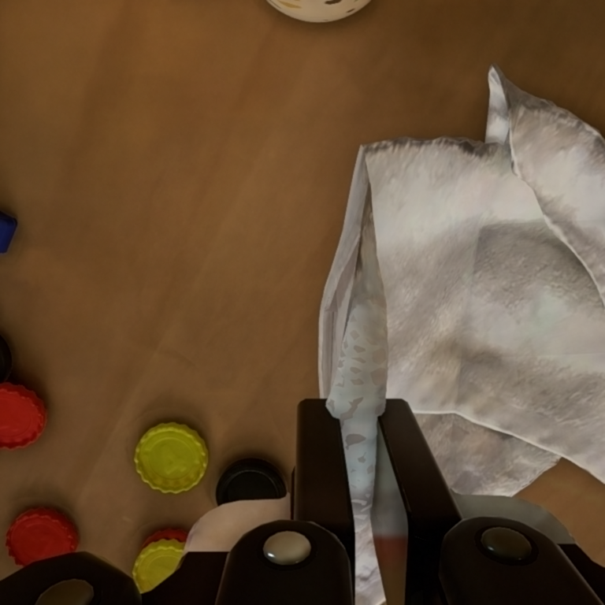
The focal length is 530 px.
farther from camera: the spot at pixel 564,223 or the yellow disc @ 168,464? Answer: yellow disc @ 168,464
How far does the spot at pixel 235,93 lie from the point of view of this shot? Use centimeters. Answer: 20.4
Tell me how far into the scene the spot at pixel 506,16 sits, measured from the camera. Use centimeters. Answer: 19.6
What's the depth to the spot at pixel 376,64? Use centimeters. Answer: 20.1
